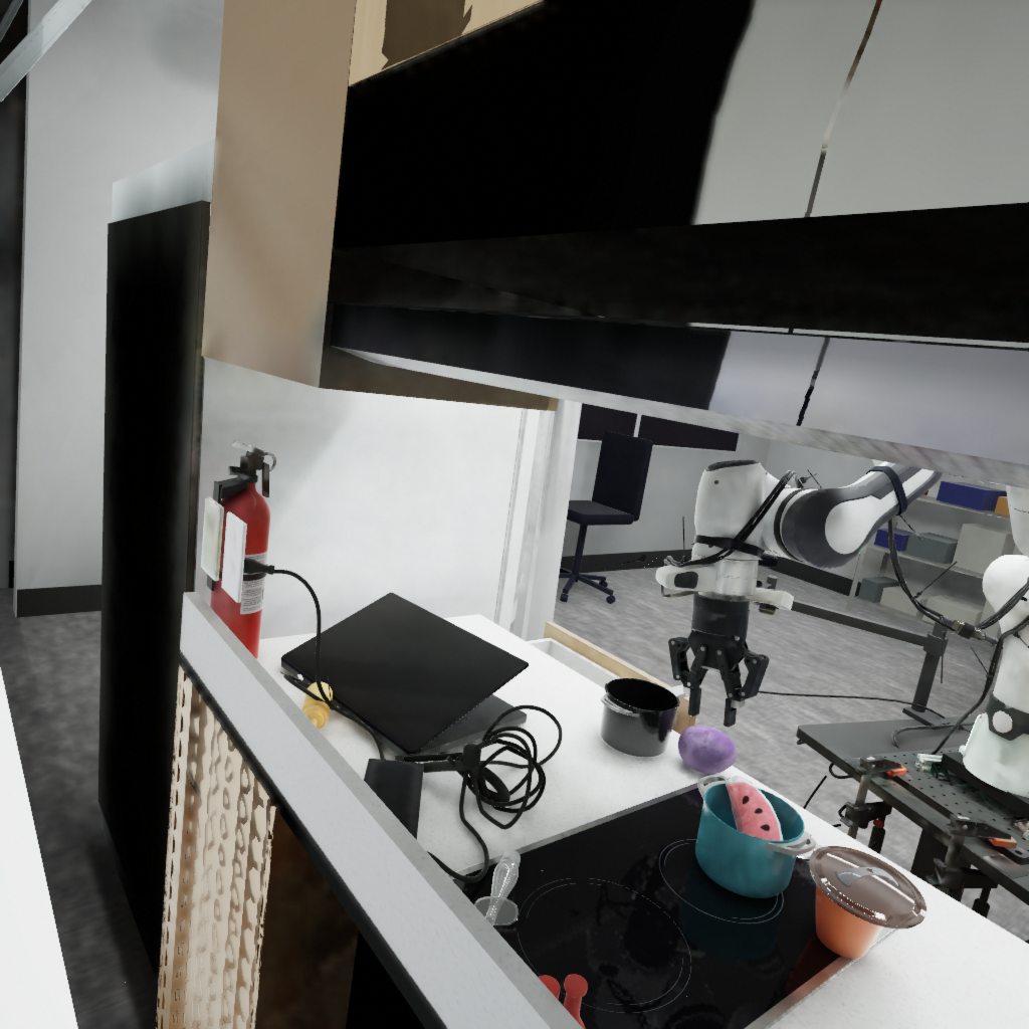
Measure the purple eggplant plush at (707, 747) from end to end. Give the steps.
True size ≈ 7.0 cm
Endpoints: (689, 766), (722, 732)
Size in the image = sqrt((722 - 689)^2 + (766 - 732)^2) = 47 px
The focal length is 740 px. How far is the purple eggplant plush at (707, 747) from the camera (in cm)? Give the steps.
Distance from the camera = focal length * true size / size in the image = 740 * 7.0 / 47 = 110.2 cm
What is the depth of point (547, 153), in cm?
52.2
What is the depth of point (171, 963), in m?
1.32
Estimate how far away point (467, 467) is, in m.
1.63
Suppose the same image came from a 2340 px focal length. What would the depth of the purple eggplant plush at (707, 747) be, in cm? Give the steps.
Distance from the camera = focal length * true size / size in the image = 2340 * 7.0 / 47 = 348.5 cm
